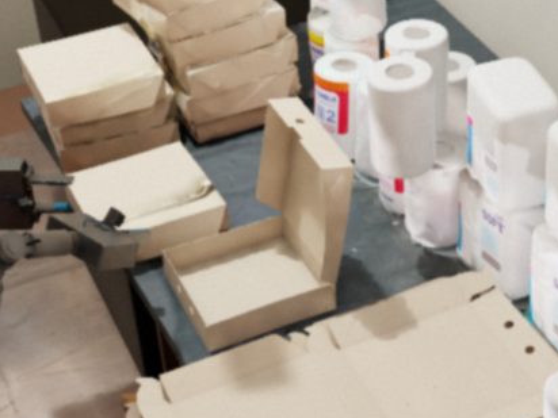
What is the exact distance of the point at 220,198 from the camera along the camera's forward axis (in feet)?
8.98

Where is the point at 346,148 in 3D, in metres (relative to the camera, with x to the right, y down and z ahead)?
(0.133, -0.121, 2.905)

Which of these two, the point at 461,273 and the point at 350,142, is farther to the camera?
the point at 350,142

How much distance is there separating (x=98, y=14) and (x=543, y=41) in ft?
3.70

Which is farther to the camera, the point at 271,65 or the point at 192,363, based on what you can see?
the point at 271,65

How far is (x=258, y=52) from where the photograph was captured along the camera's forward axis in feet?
9.76

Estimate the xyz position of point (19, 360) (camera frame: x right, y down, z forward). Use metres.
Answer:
(-0.714, 0.418, 4.018)

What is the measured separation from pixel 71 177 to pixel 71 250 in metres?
0.42

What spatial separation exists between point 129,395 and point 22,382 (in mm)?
1660

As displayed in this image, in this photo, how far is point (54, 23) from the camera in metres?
3.57

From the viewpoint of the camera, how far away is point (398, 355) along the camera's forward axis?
2.40 metres

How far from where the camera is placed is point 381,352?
241.1cm

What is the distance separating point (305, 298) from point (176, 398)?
0.32m

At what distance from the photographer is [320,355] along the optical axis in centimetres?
240.2

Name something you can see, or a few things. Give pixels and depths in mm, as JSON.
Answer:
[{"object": "white pack", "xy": [515, 152], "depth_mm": 2352}, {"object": "brown cardboard box blank", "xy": [270, 405], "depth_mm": 2318}]

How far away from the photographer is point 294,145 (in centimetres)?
262.9

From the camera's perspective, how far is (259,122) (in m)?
3.06

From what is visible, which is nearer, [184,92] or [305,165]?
[305,165]
